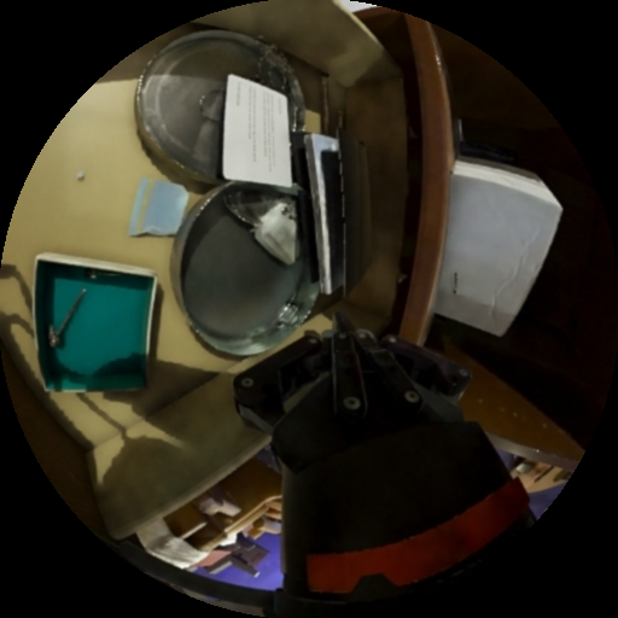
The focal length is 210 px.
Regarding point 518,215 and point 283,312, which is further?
point 283,312

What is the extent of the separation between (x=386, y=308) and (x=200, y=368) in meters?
0.20

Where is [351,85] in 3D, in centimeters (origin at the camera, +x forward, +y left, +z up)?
(14.2, -4.8, 25.1)

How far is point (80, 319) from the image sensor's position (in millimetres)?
69

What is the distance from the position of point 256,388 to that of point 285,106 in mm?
189

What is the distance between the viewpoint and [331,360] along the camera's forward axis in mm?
124

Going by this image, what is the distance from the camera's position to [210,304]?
0.461 feet

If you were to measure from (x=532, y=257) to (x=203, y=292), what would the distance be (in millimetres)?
236

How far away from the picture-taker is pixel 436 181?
9.8 cm

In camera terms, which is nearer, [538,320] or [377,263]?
[377,263]

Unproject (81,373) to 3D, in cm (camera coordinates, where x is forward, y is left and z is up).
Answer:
(7.2, 13.7, -3.9)

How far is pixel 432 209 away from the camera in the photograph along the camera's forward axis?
0.351ft

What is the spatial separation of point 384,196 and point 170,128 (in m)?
0.20

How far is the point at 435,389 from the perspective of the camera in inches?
3.73

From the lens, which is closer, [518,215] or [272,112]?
[518,215]

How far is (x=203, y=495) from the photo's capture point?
65.9 centimetres

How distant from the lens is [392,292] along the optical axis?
22.6 centimetres
